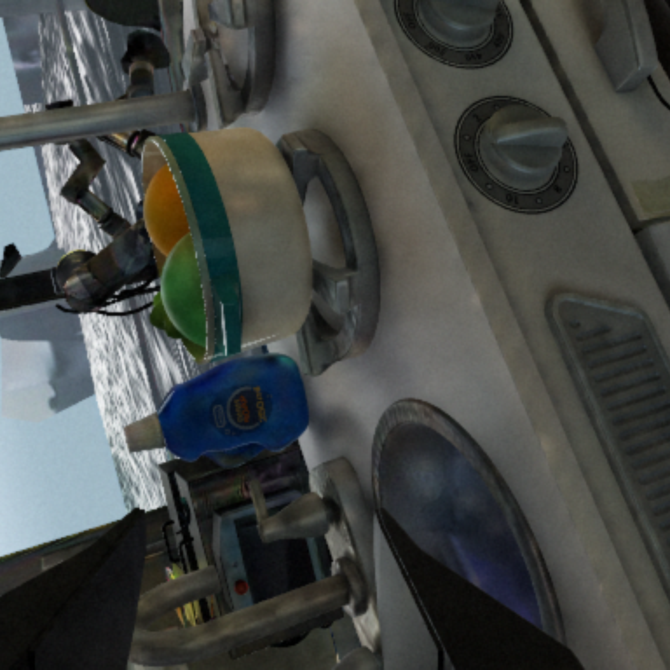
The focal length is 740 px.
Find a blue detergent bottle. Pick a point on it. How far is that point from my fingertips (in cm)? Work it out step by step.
Where the fingertips would meet: at (259, 530), depth ~ 18.9 cm
Blue detergent bottle: at (246, 393), depth ~ 50.1 cm
Forward = object depth - fingertip depth = 50.1 - 18.9 = 31.2 cm
Right of the fingertips ~ -2.6 cm
Down from the fingertips ~ -1.0 cm
Distance = sqrt(forward**2 + right**2 + down**2) = sqrt(31.2**2 + (-2.6)**2 + (-1.0)**2) = 31.3 cm
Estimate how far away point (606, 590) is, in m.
0.26
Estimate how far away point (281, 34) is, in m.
0.41
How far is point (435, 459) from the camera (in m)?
0.42
